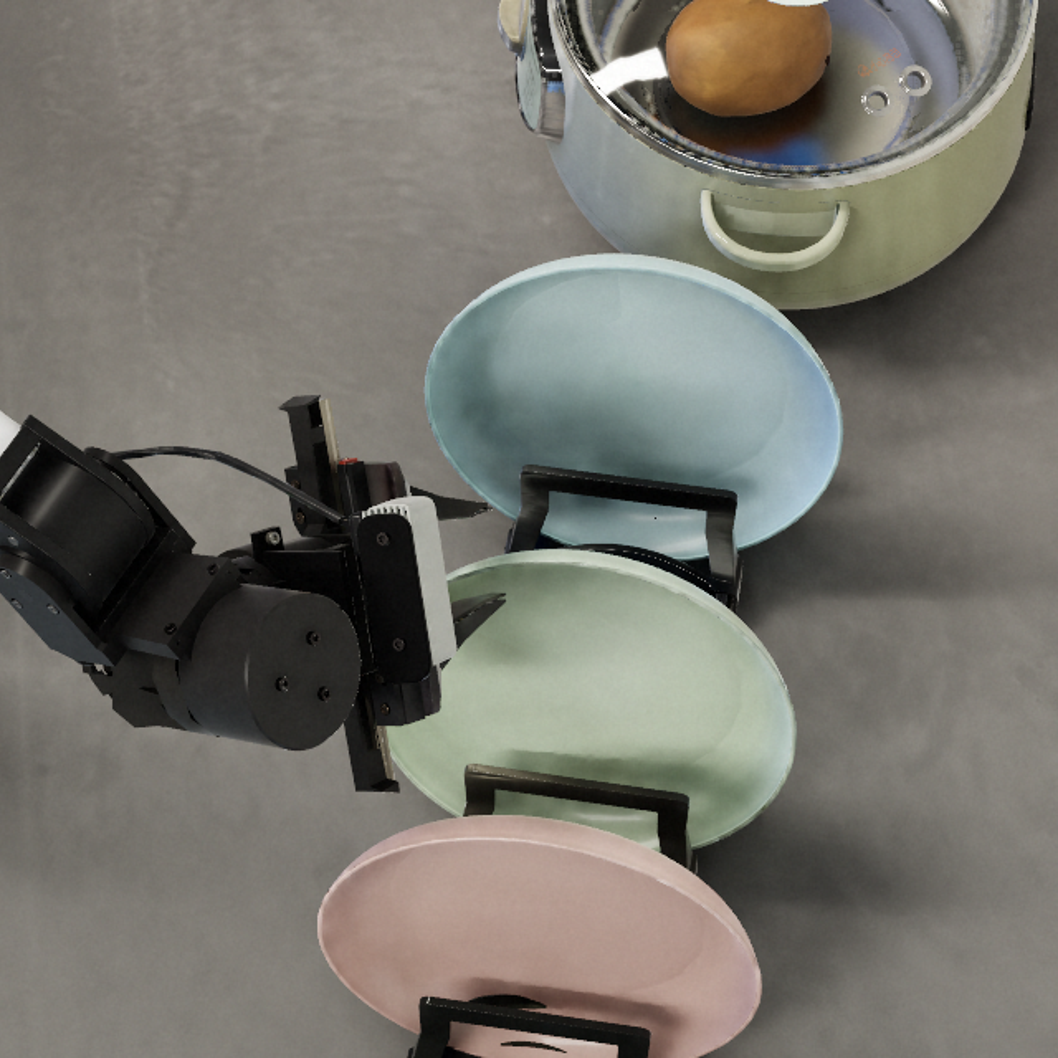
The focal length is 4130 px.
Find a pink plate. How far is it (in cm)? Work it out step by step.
Pixel: (609, 961)
Opposite edges: (319, 909), (753, 953)
Size in pixels = √((753 − 319)² + (953 − 909)²) = 436 px
Real size ≈ 19.2 cm
Distance = focal length × real size ÷ size in pixels = 4130 × 19.2 ÷ 436 = 181.9 cm
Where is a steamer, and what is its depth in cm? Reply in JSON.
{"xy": [883, 253], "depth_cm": 202.6}
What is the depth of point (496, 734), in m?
1.922
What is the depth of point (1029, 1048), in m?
1.907
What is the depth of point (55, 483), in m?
1.616
